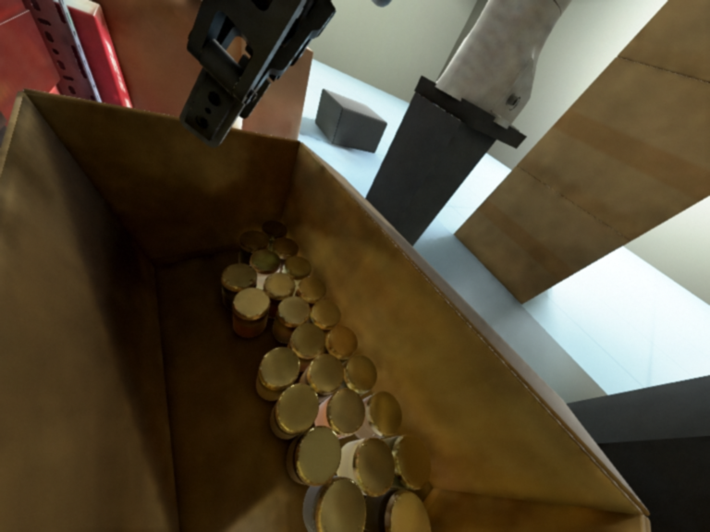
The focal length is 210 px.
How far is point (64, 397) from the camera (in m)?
0.119
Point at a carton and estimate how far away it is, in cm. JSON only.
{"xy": [545, 250], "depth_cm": 70.2}
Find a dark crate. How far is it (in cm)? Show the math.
Position in the image: (335, 113)
Endpoints: (317, 111), (381, 136)
Size in pixels = √((381 − 317)² + (136 − 111)²) = 69 px
Physical size ≈ 37.9 cm
Depth = focal length × physical size ÷ size in pixels = 210 × 37.9 ÷ 69 = 115.3 cm
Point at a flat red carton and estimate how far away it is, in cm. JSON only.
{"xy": [107, 89], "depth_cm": 44.6}
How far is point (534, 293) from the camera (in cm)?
74.0
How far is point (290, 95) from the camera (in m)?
0.775
